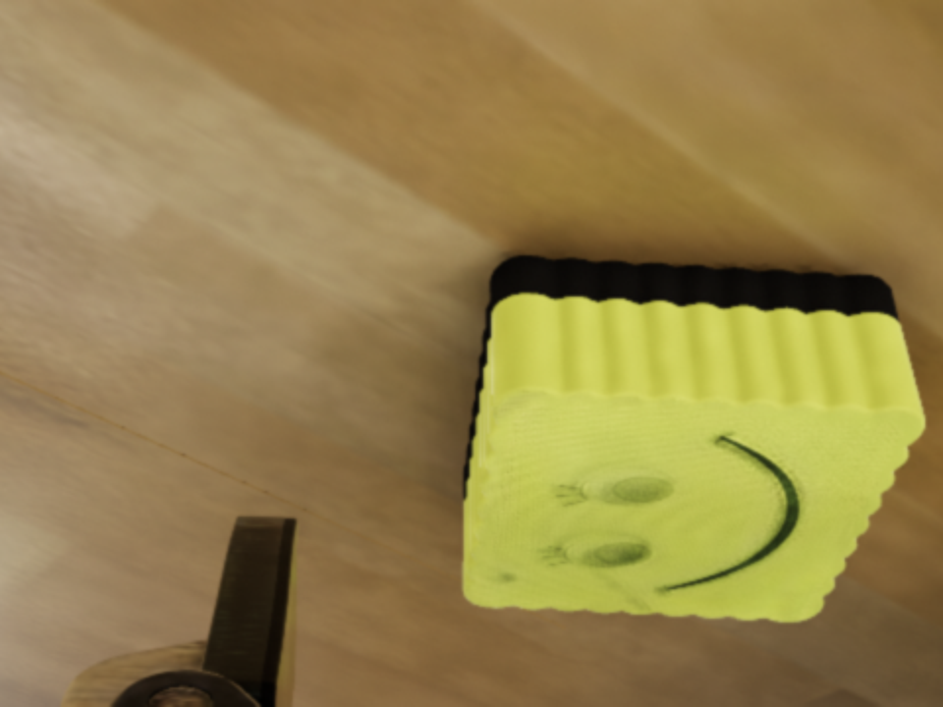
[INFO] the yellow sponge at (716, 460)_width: 5.3cm
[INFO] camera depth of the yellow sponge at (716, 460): 16.6cm
